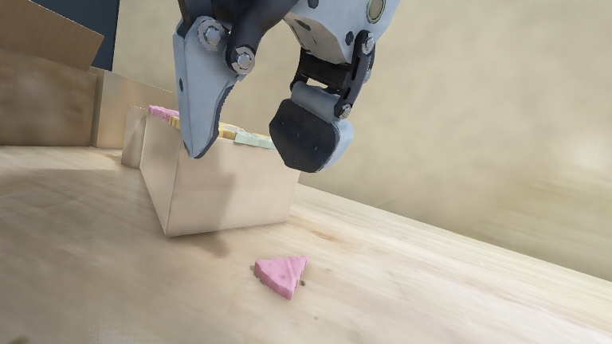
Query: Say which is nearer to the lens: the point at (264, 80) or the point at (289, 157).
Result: point at (289, 157)
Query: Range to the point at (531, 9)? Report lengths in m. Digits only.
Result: 0.371
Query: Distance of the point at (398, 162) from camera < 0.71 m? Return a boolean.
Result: true
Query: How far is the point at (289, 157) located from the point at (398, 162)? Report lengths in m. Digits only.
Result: 0.374
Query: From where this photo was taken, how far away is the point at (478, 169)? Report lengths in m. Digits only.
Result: 0.412
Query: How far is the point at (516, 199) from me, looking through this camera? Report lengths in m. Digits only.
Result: 0.402
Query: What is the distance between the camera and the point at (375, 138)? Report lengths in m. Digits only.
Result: 0.453
